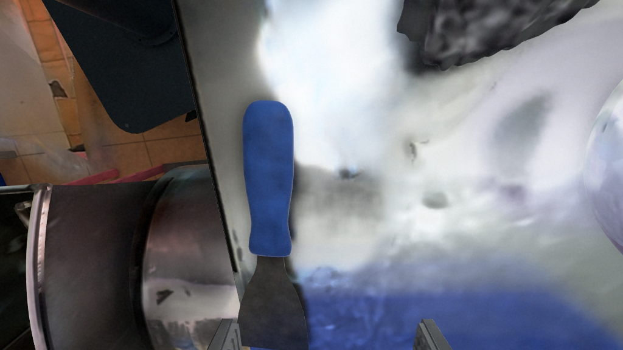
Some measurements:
nearer the camera? the blue handled scraper at pixel [274, 299] or the spot at [22, 217]
A. the spot at [22, 217]
B. the blue handled scraper at pixel [274, 299]
B. the blue handled scraper at pixel [274, 299]
nearer the camera? the spot at [183, 246] or the spot at [280, 158]
A. the spot at [280, 158]
B. the spot at [183, 246]
A. the spot at [280, 158]
nearer the camera? the spot at [106, 220] or the spot at [275, 298]
A. the spot at [106, 220]
B. the spot at [275, 298]
B. the spot at [275, 298]
Is the spot at [594, 207] more distant from the camera than 10 in?
A. No
B. Yes
A. No
the depth at the spot at [290, 248]?
A. 3.3 in
B. 6.3 in
B. 6.3 in
how far away is the spot at [280, 158] from the blue handled scraper at pixel [274, 299]
A. 2.8 in
B. 7.3 in
C. 4.5 in
D. 12.0 in
C. 4.5 in
